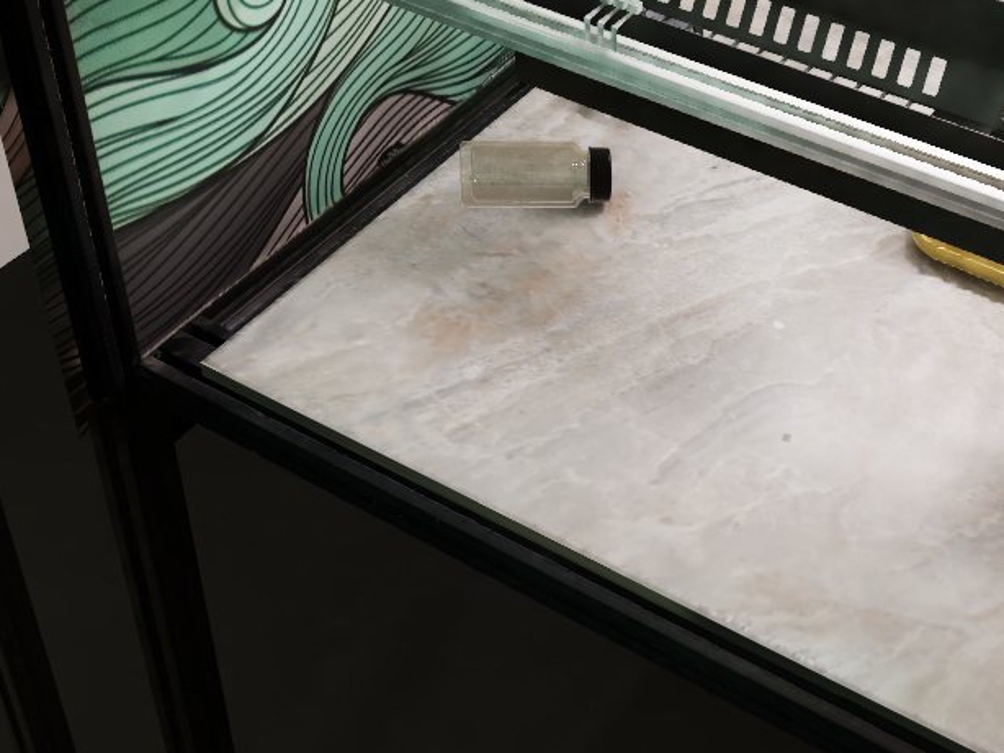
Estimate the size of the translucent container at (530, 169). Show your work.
Real size ≈ 9.8 cm
Opposite edges: (459, 174), (590, 174)
Size in the image = 590 − 459 = 131 px
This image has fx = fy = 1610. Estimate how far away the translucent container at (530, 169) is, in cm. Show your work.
Depth = focal length × real size ÷ size in the image = 1610 × 9.8 ÷ 131 = 120.4 cm
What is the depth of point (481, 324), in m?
1.12
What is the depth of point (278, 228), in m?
1.25
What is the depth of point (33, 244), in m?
1.02
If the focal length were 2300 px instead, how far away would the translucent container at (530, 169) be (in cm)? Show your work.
Depth = focal length × real size ÷ size in the image = 2300 × 9.8 ÷ 131 = 172.1 cm
